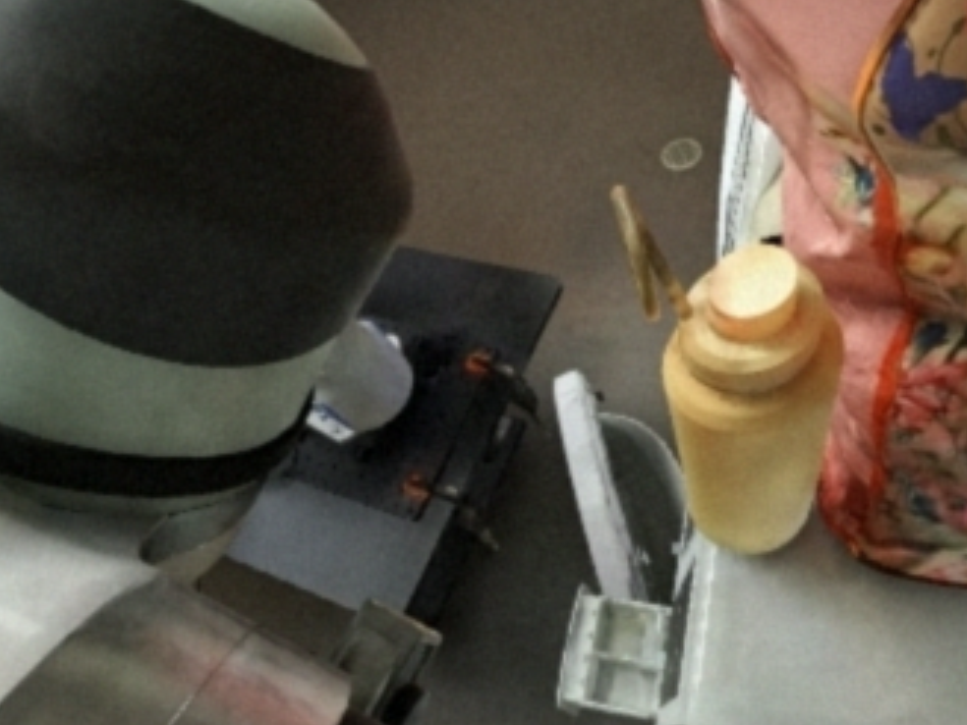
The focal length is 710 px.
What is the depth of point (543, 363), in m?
2.011
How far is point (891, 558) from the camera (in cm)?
47.1
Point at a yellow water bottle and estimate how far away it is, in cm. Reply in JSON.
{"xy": [762, 461], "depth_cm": 37.1}
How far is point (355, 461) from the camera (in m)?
1.071
